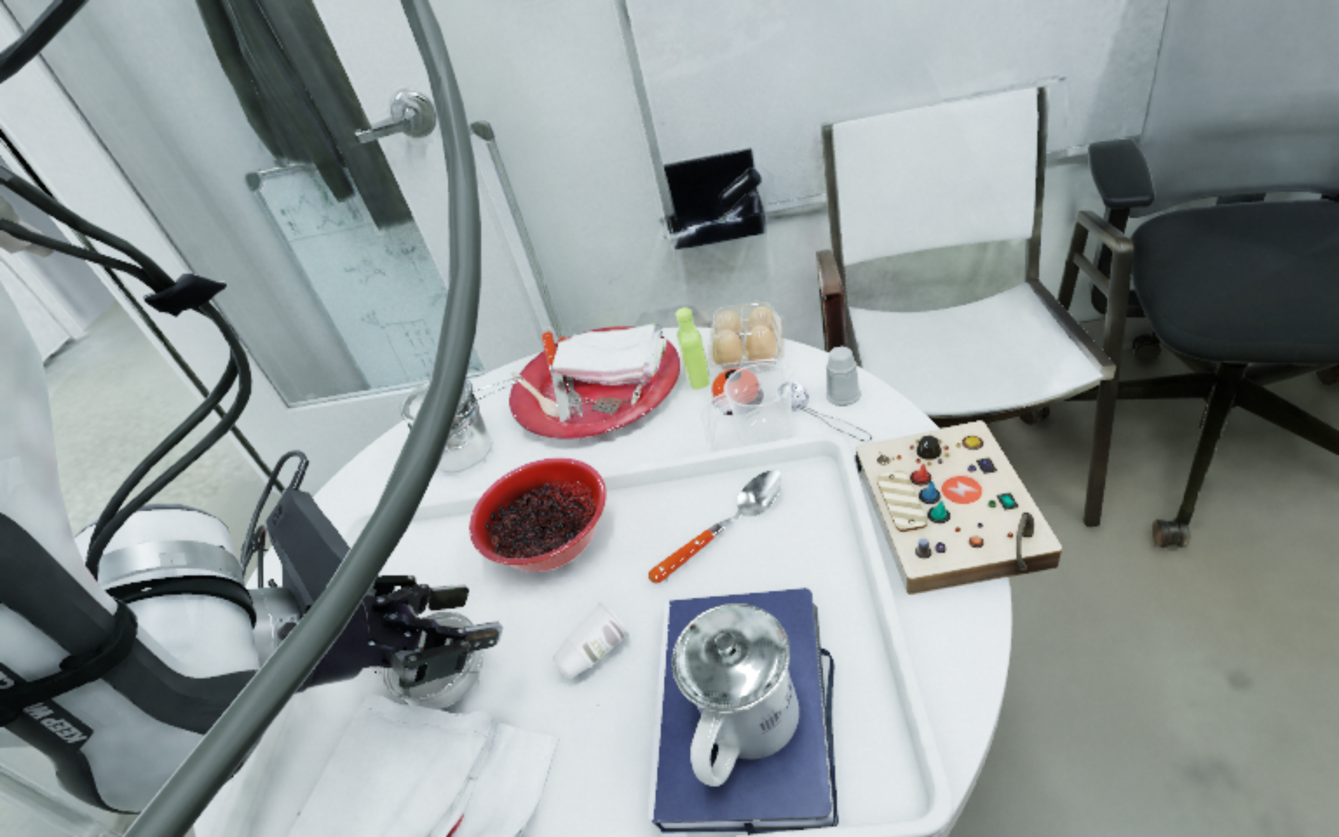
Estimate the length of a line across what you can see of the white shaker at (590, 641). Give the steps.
True size ≈ 7.4 cm
Edge pixels: (561, 671), (617, 615)
Size in pixels = √((617 - 561)² + (671 - 615)²) = 79 px
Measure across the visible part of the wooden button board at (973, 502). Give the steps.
True size ≈ 15.4 cm
Edge pixels: (878, 522), (1028, 492)
Size in pixels = √((1028 - 878)² + (522 - 492)²) = 153 px
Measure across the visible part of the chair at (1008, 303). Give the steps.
True size ≈ 54.6 cm
Edge pixels: (819, 295), (1127, 308)
Size in pixels = √((1127 - 819)² + (308 - 295)²) = 308 px
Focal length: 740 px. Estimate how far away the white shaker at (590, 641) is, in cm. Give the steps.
Depth = focal length · true size / size in pixels = 740 · 7.4 / 79 = 69.3 cm
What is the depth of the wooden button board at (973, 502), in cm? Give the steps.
Depth = focal length · true size / size in pixels = 740 · 15.4 / 153 = 74.5 cm
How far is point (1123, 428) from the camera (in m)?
1.791
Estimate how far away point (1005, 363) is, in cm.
149.0
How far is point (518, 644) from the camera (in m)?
0.785
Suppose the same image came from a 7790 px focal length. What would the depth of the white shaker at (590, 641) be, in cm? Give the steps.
Depth = focal length · true size / size in pixels = 7790 · 7.4 / 79 = 729.7 cm
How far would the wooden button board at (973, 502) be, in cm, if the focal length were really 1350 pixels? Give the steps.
Depth = focal length · true size / size in pixels = 1350 · 15.4 / 153 = 135.9 cm
